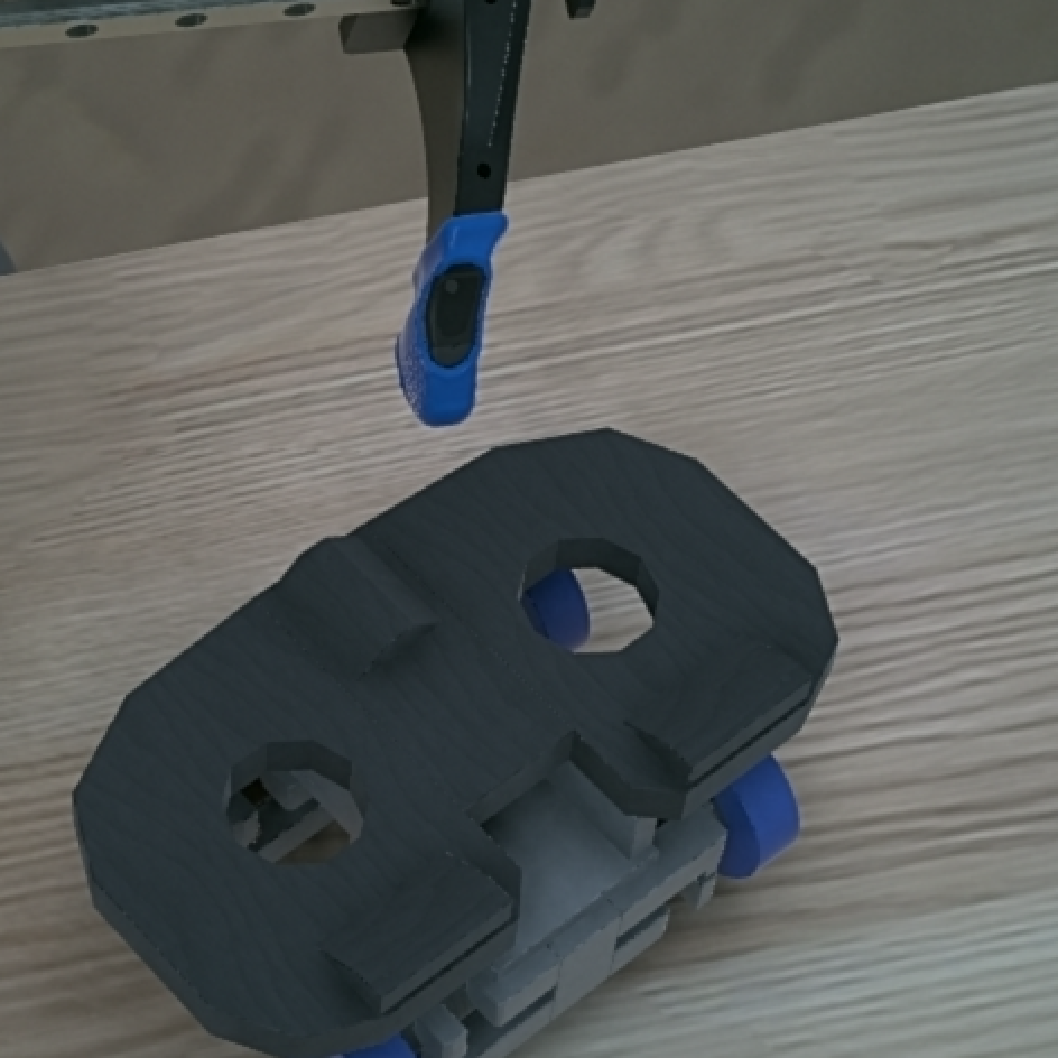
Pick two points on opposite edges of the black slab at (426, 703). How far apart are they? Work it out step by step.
True span ≈ 9.7 cm
Edges: (303, 551), (632, 956)
Span in the image = √((632 − 303)² + (956 − 551)²) = 522 px
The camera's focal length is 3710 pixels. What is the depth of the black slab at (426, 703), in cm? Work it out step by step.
Distance from the camera = focal length × true span / span in the image = 3710 × 9.7 / 522 = 68.9 cm
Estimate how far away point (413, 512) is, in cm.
68.6
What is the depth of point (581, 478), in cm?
69.2
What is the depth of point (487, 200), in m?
0.651
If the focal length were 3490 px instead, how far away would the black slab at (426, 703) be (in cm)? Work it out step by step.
Distance from the camera = focal length × true span / span in the image = 3490 × 9.7 / 522 = 64.9 cm
